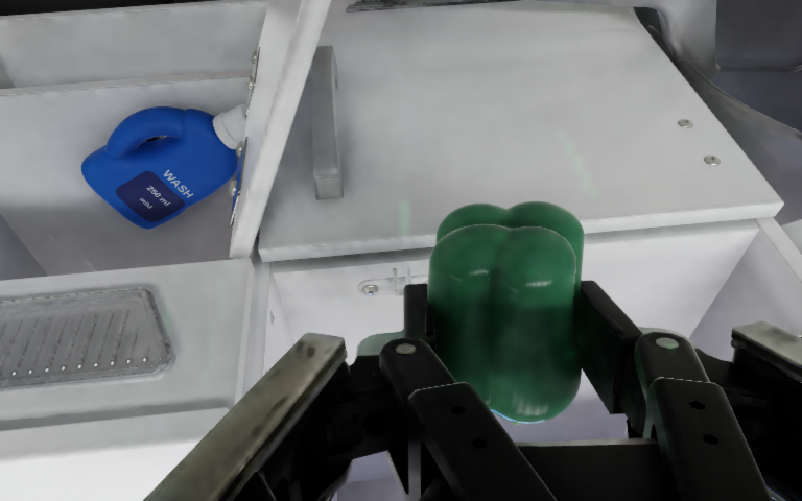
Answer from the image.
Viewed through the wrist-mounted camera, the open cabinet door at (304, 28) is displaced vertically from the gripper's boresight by 8.0 cm up.
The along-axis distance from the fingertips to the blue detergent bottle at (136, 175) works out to 23.6 cm.
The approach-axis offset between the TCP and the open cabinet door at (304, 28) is 4.9 cm.
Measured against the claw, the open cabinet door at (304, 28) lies left.
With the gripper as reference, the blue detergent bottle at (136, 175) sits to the left.
